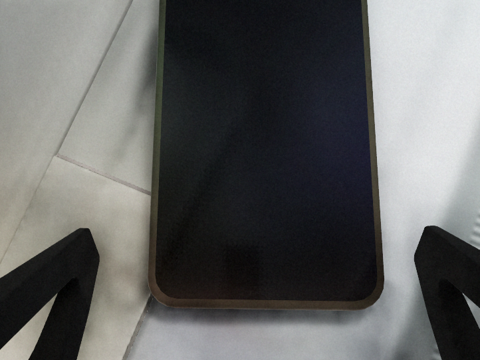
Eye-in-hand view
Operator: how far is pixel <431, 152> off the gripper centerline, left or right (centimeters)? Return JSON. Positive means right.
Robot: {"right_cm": 6.3}
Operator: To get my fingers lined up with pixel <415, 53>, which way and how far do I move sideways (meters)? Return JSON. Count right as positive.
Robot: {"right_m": 0.060}
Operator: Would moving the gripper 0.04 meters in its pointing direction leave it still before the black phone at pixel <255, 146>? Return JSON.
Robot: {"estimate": false}
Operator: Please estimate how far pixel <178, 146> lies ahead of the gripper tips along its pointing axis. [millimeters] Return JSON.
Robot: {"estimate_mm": 28}
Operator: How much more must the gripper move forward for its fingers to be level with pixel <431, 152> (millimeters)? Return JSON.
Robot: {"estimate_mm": 34}
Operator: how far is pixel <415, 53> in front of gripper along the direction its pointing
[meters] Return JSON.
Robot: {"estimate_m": 0.062}
